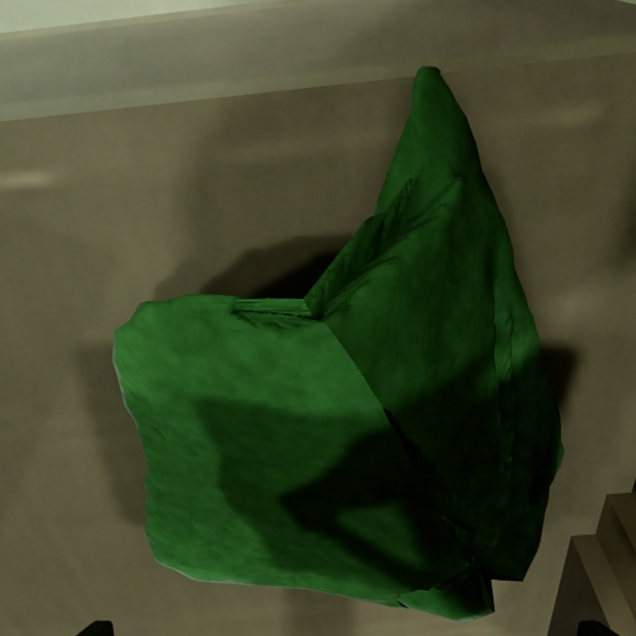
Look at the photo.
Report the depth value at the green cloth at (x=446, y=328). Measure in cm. It's 11.5cm away.
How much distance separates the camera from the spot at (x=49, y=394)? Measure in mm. 162mm from the camera.
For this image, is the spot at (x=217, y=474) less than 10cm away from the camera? no
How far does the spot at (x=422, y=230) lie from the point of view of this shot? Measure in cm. Looks like 10.5cm.
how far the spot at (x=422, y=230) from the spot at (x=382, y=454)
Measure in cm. Approximately 4.2cm.
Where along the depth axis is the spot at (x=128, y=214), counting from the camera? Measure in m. Somewhere near 0.133m.
